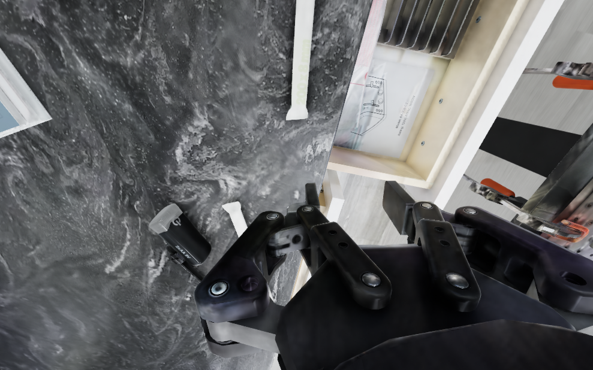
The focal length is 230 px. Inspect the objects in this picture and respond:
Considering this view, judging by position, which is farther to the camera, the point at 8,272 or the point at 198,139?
the point at 8,272

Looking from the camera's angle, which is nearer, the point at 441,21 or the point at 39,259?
the point at 441,21

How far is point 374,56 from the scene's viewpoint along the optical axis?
0.345 metres

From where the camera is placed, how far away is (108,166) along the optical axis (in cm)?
27.6

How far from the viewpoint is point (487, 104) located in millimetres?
275

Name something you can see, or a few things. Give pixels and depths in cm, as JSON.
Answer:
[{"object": "printed sheet", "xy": [389, 130], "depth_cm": 39.0}, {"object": "long white wrapped straw", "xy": [237, 212], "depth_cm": 28.4}, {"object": "slotted rack", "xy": [411, 35], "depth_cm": 31.7}]

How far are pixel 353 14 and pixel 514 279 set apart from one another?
0.718ft

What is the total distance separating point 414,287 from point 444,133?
0.318m

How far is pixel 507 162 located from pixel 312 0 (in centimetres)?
139.0

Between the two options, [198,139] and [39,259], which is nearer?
[198,139]

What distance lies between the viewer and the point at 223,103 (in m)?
0.238

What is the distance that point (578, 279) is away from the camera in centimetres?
7.3

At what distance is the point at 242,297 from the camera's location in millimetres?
71

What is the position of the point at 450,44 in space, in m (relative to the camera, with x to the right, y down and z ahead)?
(0.205, -0.188, 0.308)

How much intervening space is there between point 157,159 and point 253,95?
0.139 m

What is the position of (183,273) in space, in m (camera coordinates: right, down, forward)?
(-0.175, 0.137, 0.353)

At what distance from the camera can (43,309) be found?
410mm

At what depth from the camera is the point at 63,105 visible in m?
0.247
